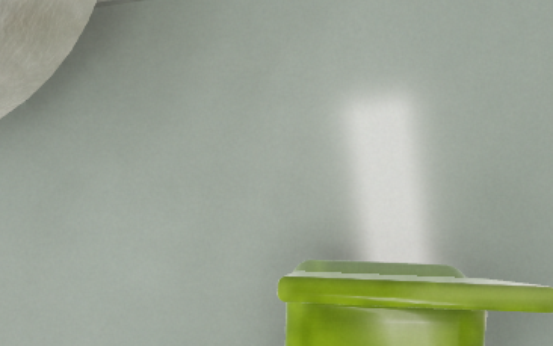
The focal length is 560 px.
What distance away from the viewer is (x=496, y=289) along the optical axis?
0.061 m

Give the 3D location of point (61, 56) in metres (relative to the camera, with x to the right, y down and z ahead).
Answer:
(-0.036, -0.019, 0.098)

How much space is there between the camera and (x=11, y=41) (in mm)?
81

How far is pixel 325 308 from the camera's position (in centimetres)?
9.0

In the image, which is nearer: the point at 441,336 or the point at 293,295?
the point at 293,295

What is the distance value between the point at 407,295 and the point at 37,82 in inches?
2.84

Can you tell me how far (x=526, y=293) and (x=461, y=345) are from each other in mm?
32

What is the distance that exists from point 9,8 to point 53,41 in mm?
16

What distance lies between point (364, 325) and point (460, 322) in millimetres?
15

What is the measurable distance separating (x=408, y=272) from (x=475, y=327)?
16 millimetres

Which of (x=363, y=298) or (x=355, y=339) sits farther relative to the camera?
(x=355, y=339)

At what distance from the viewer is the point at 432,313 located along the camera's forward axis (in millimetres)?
88

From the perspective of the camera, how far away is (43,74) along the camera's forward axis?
0.098 metres

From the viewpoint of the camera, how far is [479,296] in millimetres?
60

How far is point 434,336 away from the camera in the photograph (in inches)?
3.49

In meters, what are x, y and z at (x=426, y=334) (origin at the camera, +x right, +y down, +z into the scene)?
(0.025, 0.026, 0.089)

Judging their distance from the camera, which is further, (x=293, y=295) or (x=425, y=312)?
(x=425, y=312)

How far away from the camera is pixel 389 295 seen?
0.201 ft

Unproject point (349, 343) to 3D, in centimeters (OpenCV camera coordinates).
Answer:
(1.2, 2.8, 9.0)

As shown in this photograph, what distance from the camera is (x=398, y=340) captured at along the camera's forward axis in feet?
0.293
